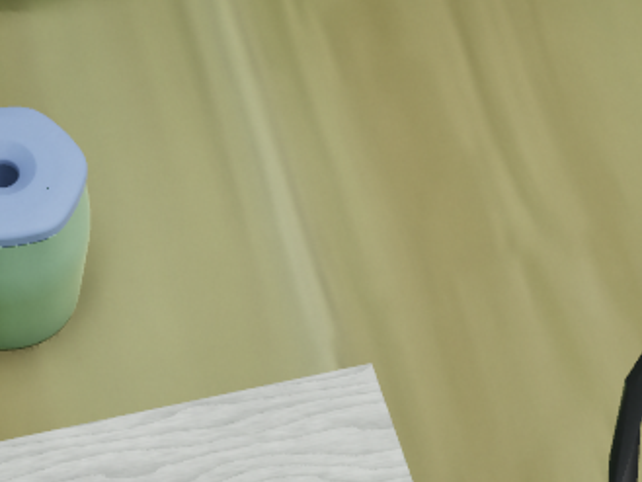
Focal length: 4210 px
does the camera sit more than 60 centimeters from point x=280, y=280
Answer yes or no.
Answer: yes
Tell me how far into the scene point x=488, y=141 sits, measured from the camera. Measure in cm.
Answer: 123 centimeters
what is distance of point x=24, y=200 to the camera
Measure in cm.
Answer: 114 centimeters
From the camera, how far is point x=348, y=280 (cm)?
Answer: 120 centimeters
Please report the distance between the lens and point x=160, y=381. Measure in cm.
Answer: 118 centimeters
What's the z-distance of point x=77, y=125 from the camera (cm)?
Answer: 123 centimeters
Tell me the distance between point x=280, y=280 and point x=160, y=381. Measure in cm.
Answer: 5 centimeters
